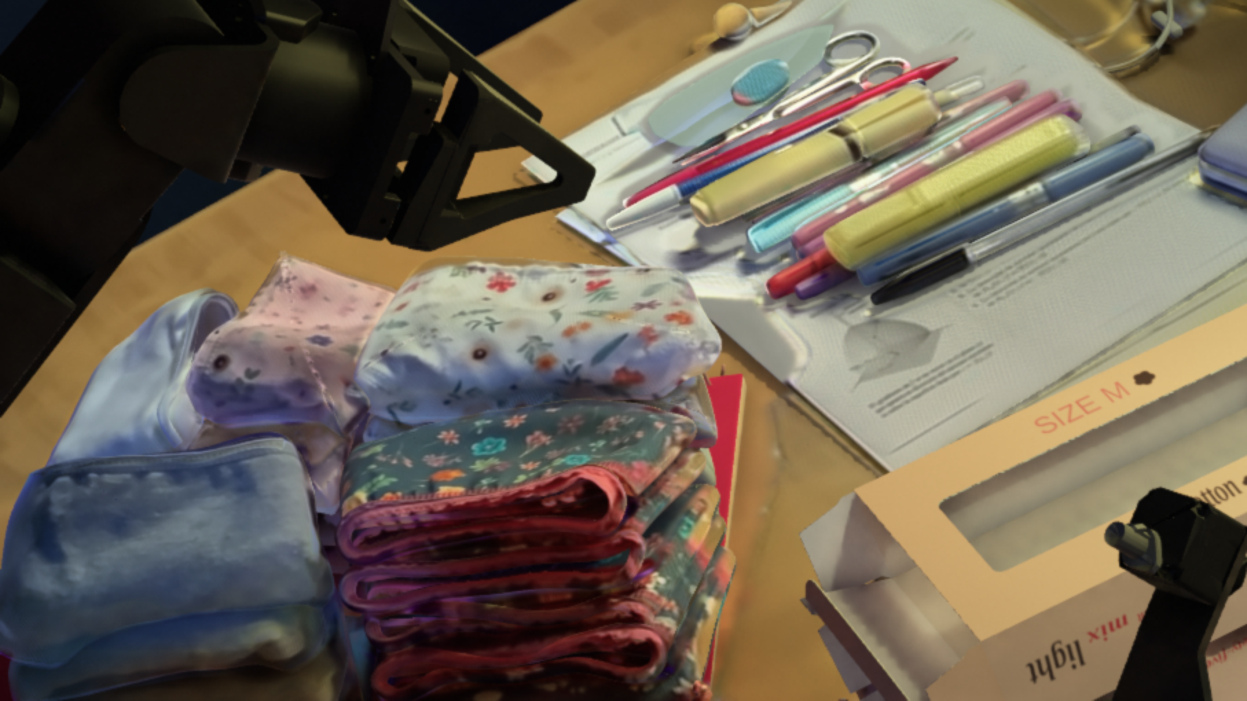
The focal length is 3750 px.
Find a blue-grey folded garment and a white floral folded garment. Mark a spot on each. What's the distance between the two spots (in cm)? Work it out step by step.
Blue-grey folded garment: at (300, 637), depth ~ 137.6 cm
White floral folded garment: at (519, 315), depth ~ 144.0 cm
Gap in the image plane ~ 14.1 cm
Depth gap = 144.0 - 137.6 = 6.4 cm
Straight-line distance = sqrt(gap in the image plane**2 + depth gap**2) = sqrt(14.1**2 + 6.4**2) = 15.5 cm
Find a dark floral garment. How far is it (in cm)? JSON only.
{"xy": [492, 663], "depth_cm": 137.4}
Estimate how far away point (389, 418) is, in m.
1.439
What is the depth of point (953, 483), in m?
1.272
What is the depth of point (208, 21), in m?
1.335
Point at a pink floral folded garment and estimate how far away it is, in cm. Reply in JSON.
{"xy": [307, 362], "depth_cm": 142.9}
